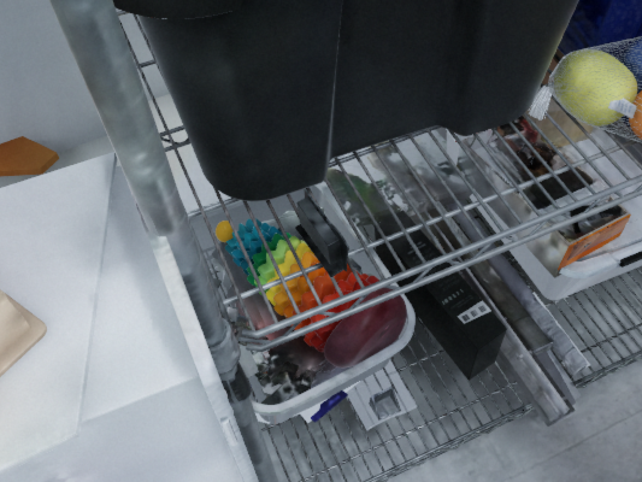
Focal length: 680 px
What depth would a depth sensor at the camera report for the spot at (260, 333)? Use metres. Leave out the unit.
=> 0.56
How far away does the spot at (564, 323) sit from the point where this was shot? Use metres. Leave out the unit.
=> 1.37
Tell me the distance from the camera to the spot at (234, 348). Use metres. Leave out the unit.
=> 0.57
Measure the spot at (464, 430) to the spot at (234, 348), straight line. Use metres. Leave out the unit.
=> 0.80
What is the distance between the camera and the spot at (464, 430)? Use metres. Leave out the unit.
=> 1.25
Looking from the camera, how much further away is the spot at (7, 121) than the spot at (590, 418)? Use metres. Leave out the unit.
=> 0.31
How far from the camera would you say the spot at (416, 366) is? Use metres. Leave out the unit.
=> 1.33
